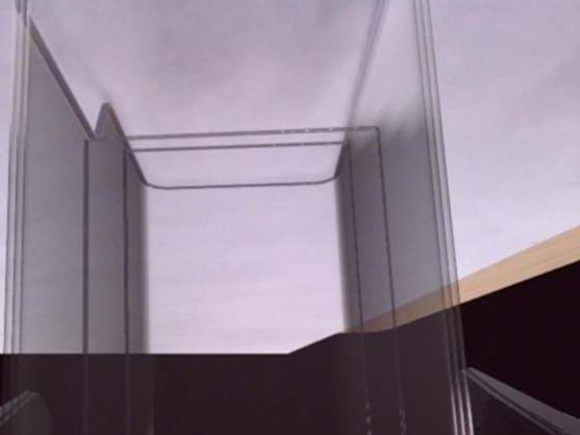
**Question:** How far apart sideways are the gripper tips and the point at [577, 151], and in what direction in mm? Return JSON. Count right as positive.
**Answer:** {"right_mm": 101}

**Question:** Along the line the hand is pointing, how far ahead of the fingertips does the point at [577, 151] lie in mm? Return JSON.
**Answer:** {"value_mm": 82}

